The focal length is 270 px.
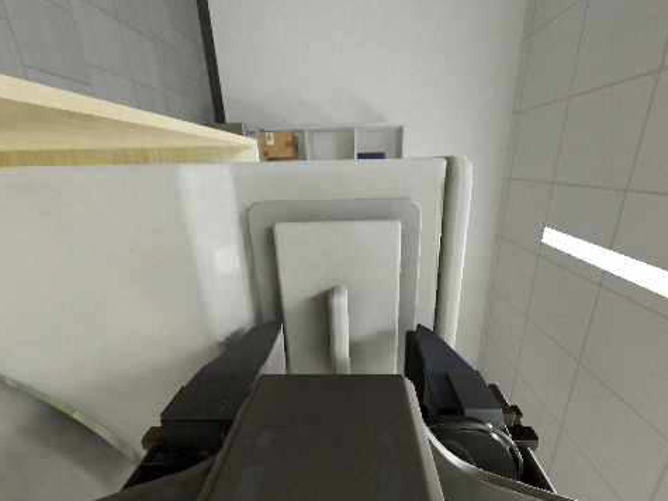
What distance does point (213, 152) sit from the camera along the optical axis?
0.454m

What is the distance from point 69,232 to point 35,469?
94 millimetres

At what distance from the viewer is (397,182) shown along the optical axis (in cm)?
10.4

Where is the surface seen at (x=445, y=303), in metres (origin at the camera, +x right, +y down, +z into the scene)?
(0.050, 0.023, 0.116)

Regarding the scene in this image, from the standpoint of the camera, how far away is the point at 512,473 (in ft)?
0.188

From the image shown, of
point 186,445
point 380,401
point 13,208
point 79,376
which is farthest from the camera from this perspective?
point 79,376

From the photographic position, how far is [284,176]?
10.6cm

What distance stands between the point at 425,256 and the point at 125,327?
12.0 centimetres

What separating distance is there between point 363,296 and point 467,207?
0.179ft

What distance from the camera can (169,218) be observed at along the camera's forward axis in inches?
3.78

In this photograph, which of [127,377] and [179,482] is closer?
[179,482]

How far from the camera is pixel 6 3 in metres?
1.160

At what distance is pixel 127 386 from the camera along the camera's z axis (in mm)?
120

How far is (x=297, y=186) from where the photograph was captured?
0.107 m

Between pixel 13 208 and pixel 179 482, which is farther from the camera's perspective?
pixel 13 208

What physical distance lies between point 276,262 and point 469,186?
0.082 metres

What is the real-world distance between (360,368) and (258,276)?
61 mm

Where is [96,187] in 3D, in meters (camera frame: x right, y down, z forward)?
(-0.075, -0.020, 0.094)

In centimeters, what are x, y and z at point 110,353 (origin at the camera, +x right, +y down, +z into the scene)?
(-8.6, 4.0, 11.5)

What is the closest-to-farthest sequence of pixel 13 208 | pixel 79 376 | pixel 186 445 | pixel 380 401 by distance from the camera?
1. pixel 380 401
2. pixel 186 445
3. pixel 13 208
4. pixel 79 376

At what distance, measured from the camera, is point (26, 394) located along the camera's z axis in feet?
0.412

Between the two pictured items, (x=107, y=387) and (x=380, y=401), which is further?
(x=107, y=387)

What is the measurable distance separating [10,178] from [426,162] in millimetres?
138
